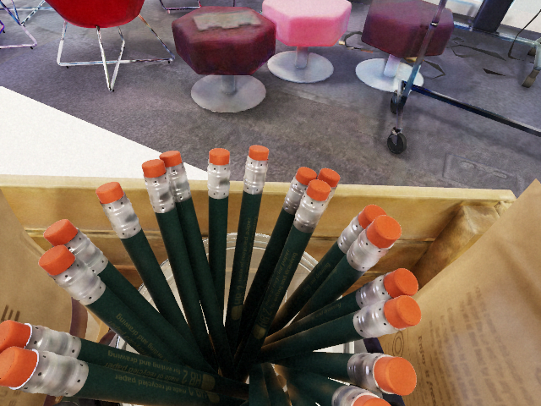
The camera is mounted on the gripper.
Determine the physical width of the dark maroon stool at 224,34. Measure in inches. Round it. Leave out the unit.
17
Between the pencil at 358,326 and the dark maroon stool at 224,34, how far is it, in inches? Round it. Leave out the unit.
64
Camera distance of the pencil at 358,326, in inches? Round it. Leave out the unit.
3
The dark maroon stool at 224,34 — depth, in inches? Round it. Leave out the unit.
58
